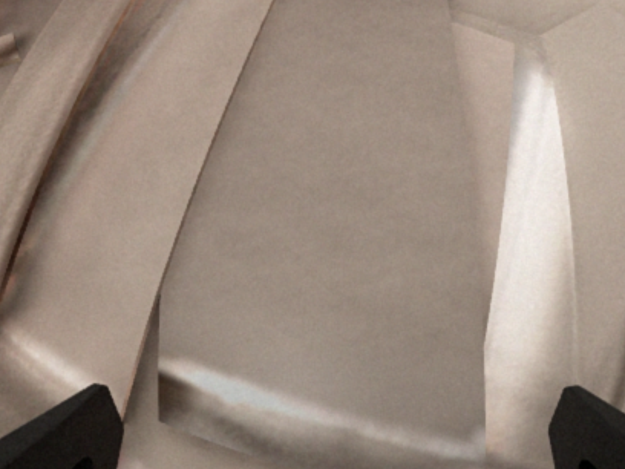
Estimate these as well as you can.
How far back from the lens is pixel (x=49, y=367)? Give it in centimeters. around 11.7 centimetres
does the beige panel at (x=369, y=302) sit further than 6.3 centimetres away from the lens yep
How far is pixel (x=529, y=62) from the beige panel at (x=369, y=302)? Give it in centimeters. around 11.2 centimetres
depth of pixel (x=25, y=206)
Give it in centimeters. around 12.1 centimetres
